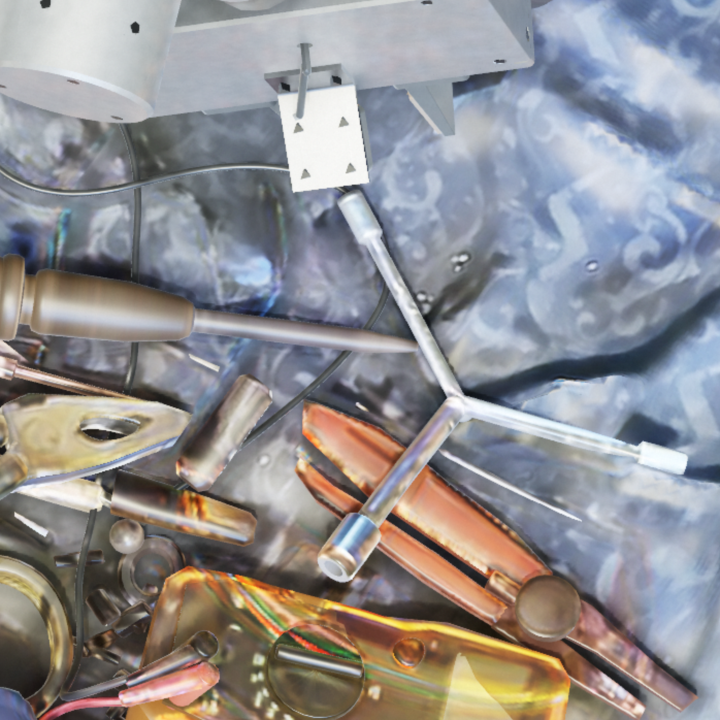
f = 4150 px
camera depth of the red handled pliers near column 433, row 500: 1.6m
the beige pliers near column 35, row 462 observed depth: 1.5m
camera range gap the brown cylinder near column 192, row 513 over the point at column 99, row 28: 0.3m
